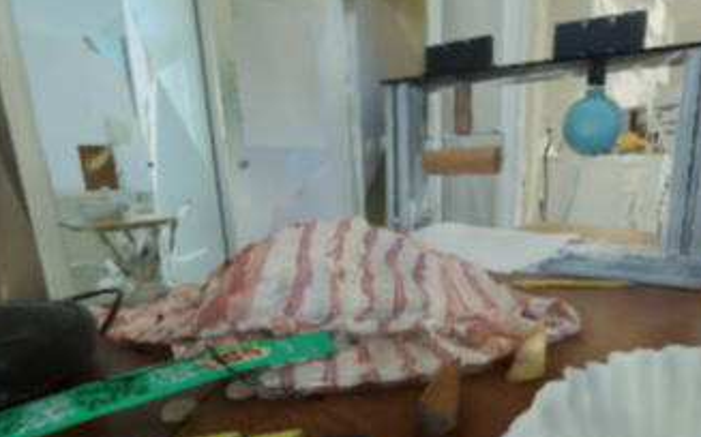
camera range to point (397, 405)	24.9cm.
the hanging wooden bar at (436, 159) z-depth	62.2cm.
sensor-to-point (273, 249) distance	37.5cm.
